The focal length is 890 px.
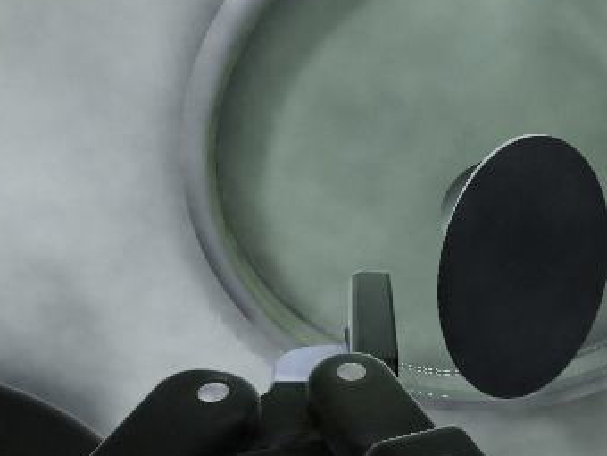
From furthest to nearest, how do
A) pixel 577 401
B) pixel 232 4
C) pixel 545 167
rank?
pixel 577 401
pixel 232 4
pixel 545 167

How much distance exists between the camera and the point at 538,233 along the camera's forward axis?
0.169m

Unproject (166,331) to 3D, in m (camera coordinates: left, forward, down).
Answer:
(0.039, 0.257, 0.030)

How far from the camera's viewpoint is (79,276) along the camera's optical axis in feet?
0.815

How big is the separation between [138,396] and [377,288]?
138 millimetres

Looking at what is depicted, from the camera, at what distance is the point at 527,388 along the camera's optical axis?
7.52 inches

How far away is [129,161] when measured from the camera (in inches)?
9.01

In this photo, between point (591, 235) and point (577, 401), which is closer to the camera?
point (591, 235)

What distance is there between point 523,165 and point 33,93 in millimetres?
123

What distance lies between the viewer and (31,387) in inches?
10.67

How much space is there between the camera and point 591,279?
17.4cm

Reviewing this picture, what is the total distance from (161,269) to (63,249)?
2.7 cm

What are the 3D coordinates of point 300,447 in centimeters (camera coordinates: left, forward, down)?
(0.0, 11.6, 2.9)

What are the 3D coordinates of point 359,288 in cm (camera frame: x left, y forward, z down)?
(-1.0, 15.4, 1.1)

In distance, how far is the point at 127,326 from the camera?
0.843ft

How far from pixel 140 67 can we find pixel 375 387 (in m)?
0.124

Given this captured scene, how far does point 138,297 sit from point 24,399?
0.147 feet

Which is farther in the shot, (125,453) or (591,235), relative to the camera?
(591,235)

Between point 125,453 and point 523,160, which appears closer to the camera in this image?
point 125,453

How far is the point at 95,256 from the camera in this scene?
24.5 cm

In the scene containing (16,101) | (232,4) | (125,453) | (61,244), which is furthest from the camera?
(61,244)

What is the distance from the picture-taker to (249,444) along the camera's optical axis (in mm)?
115

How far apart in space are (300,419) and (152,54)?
0.120 meters
